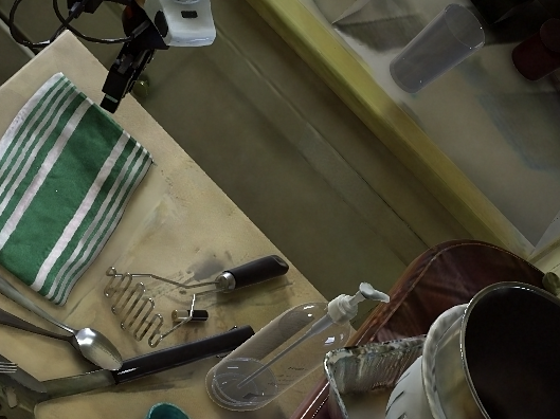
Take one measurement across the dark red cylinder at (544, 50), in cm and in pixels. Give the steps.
Real span ≈ 6.6 cm
Edges: (533, 35), (558, 68)
Apparent span = √((558 − 533)² + (68 − 35)²) = 41 px
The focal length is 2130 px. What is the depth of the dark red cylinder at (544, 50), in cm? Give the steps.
Distance = focal length × real span ÷ apparent span = 2130 × 6.6 ÷ 41 = 342.9 cm
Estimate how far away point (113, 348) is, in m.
2.535
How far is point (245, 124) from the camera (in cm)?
323.8
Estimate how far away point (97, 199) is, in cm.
267.0
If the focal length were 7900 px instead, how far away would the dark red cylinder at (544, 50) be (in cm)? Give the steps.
Distance = focal length × real span ÷ apparent span = 7900 × 6.6 ÷ 41 = 1271.7 cm
